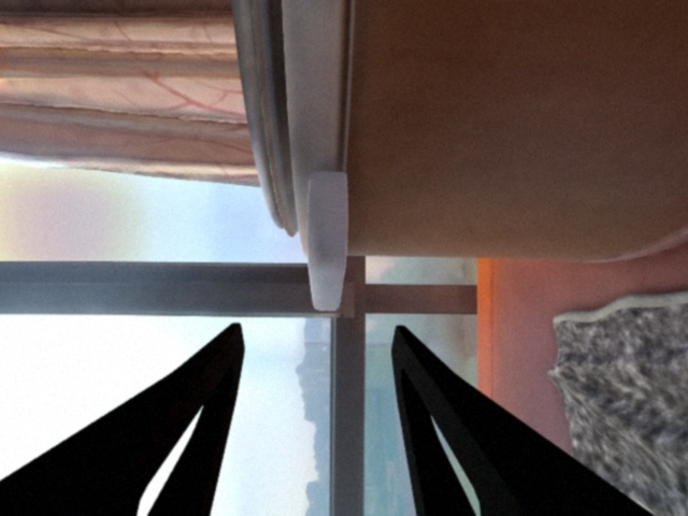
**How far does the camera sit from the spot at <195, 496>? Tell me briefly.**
About 80 mm from the camera.

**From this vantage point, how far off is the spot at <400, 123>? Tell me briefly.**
109 mm, roughly.

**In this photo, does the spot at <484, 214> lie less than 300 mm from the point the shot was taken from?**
Yep.

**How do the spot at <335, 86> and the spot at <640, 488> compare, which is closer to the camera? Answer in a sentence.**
The spot at <335, 86> is the nearer one.

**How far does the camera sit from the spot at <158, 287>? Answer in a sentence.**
It's roughly 578 mm from the lens.

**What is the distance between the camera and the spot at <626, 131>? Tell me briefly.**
Around 114 mm.

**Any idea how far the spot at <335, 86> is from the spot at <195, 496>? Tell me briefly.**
Roughly 124 mm.

